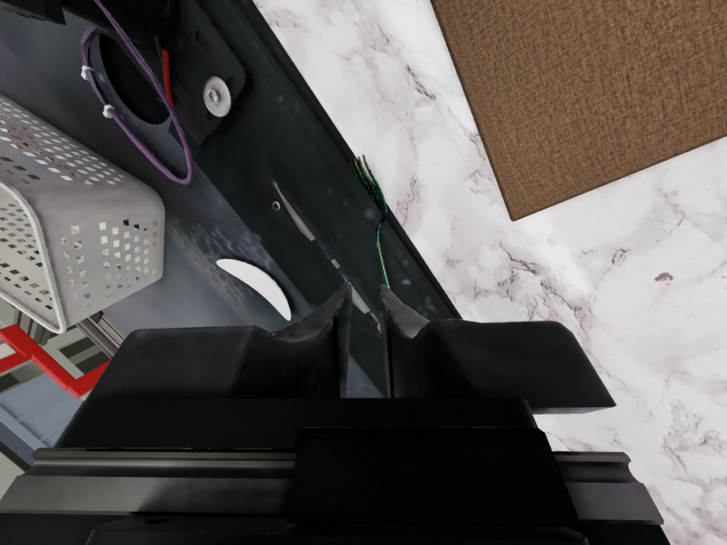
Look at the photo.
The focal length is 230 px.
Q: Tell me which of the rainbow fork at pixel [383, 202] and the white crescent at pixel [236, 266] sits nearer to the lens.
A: The rainbow fork.
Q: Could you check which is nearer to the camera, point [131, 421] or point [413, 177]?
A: Point [131, 421].
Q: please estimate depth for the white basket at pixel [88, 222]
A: 218mm.
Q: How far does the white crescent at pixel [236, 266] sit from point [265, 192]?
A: 96mm.
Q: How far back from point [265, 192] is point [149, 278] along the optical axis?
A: 80mm.
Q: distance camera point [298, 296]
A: 277mm.
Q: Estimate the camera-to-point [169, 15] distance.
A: 180mm.
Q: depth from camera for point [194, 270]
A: 312mm.
